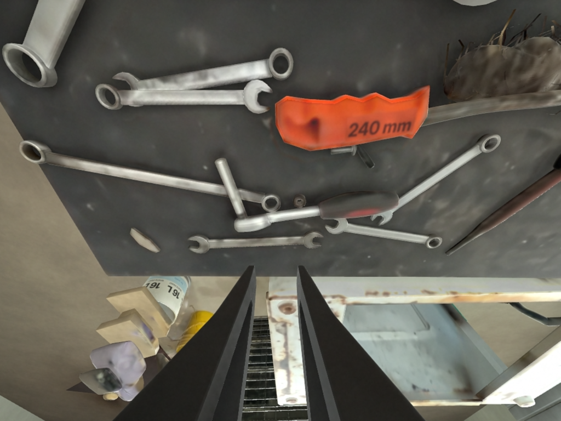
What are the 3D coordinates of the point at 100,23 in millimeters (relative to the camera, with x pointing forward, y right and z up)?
(113, -110, 114)

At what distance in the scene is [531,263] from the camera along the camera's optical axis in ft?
0.691

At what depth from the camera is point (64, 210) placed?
107.5cm

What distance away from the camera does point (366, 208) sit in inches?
5.85

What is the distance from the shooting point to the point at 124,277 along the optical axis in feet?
4.392

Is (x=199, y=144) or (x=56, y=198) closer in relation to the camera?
(x=199, y=144)

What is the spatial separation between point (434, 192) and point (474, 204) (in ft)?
0.143

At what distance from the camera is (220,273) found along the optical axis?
0.215m

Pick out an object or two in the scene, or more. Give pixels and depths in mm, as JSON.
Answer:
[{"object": "orange handled wire brush", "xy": [498, 80], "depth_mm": 113}, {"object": "small ratchet", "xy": [331, 206], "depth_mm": 153}, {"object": "long ring wrench", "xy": [198, 184], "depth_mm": 156}, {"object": "dull open-end wrench", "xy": [281, 241], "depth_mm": 188}, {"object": "large silver wrench", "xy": [51, 28], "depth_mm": 105}]

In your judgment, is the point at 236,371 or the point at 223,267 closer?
the point at 236,371

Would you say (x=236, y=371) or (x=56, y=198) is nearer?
(x=236, y=371)

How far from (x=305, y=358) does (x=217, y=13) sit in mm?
187

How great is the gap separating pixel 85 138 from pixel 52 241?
1689mm

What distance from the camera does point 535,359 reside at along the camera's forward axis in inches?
12.67

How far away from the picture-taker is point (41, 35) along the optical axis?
0.350 ft

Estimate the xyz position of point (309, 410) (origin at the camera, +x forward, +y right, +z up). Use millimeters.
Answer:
(65, 10, -70)

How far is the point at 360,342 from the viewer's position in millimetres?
541

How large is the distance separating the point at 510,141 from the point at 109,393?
1.337 m
